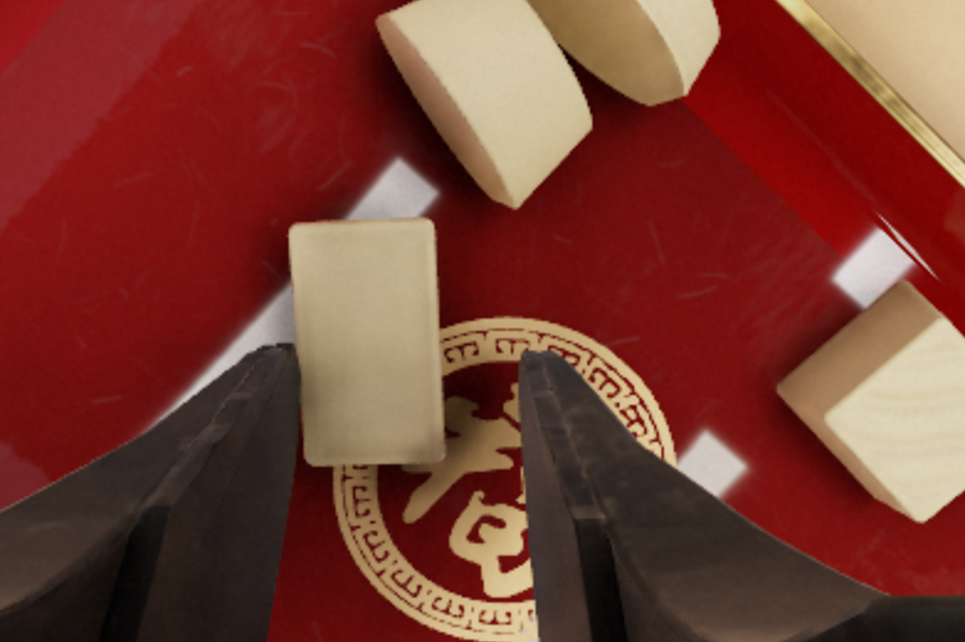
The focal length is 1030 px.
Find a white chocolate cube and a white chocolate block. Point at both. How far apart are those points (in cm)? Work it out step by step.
White chocolate cube: at (953, 428), depth ≈ 14.9 cm
White chocolate block: at (356, 406), depth ≈ 15.3 cm
Offset in the image plane ≈ 8.7 cm
Depth offset = 15.3 − 14.9 = 0.4 cm
Straight-line distance = √(offset in the image plane² + depth offset²) = √(8.7² + 0.4²) = 8.7 cm
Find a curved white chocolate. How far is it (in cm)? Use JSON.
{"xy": [588, 3], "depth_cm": 14.1}
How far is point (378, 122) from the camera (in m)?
0.159
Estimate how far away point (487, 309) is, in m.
0.163
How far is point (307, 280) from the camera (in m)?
0.149
